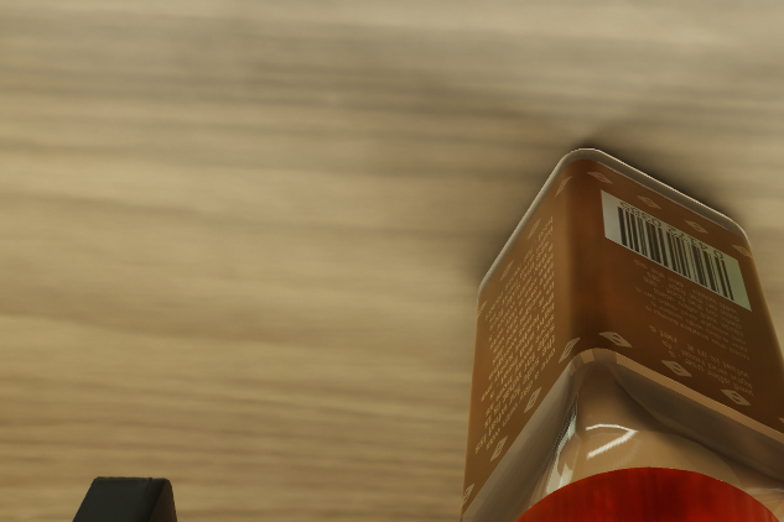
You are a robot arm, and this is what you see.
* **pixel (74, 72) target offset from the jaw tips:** 9.3 cm to the left; 0.2 cm up; 12.2 cm forward
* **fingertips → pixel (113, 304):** 16.3 cm
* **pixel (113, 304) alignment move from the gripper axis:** 9.3 cm to the left; 5.0 cm down
